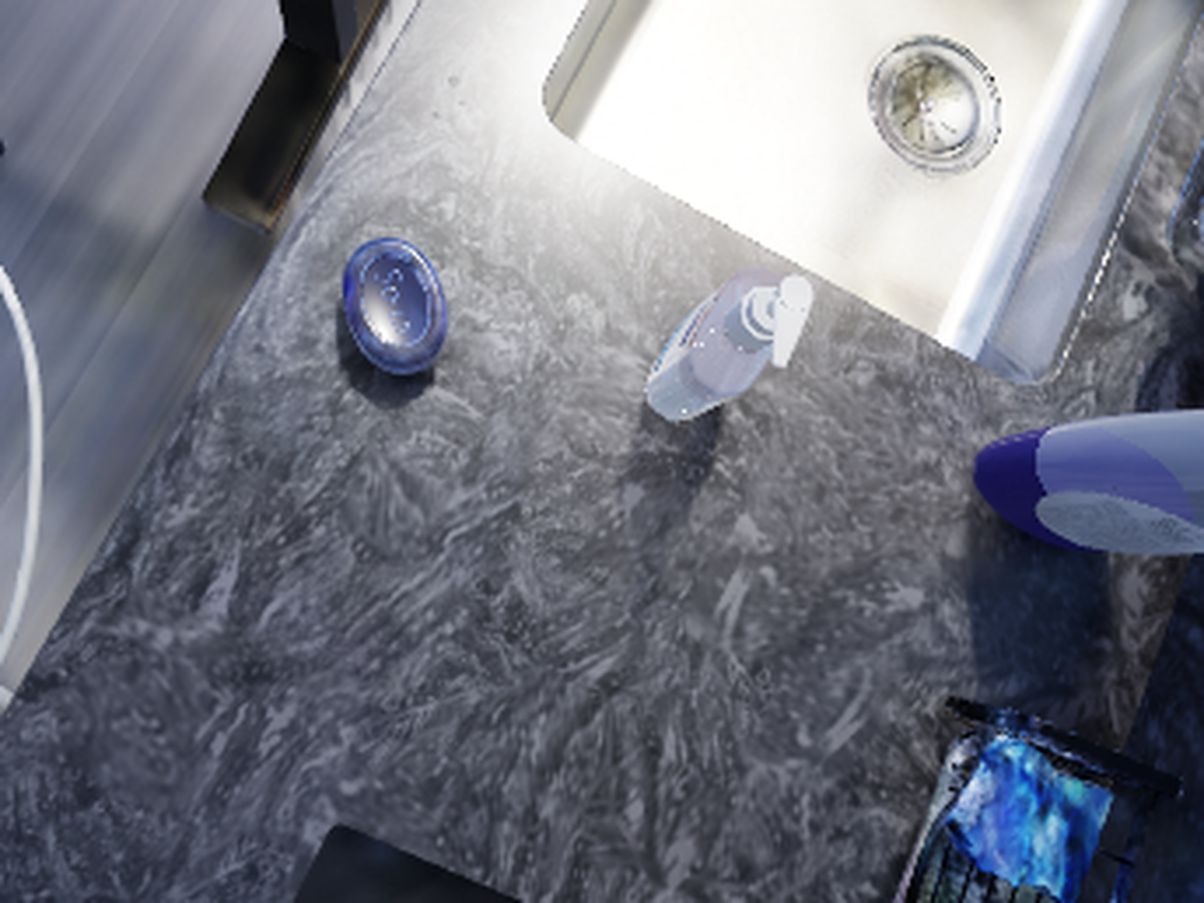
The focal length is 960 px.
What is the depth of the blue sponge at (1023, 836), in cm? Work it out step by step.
Actual span ≈ 6.6 cm
Endpoints: (1002, 877), (1057, 773)
Span in pixels = √((1057 − 1002)² + (877 − 773)²) = 118 px
Depth = focal length × actual span ÷ span in pixels = 960 × 6.6 ÷ 118 = 53.7 cm
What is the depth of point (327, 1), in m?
1.17
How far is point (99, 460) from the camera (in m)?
1.30
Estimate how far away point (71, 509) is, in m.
1.28
